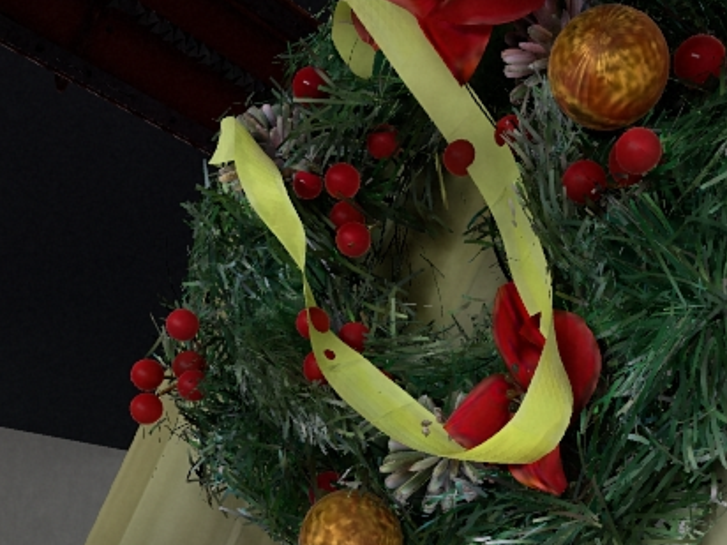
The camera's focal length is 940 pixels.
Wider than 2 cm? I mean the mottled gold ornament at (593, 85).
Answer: Yes
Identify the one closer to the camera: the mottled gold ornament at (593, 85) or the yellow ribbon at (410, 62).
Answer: The mottled gold ornament, by the look of it.
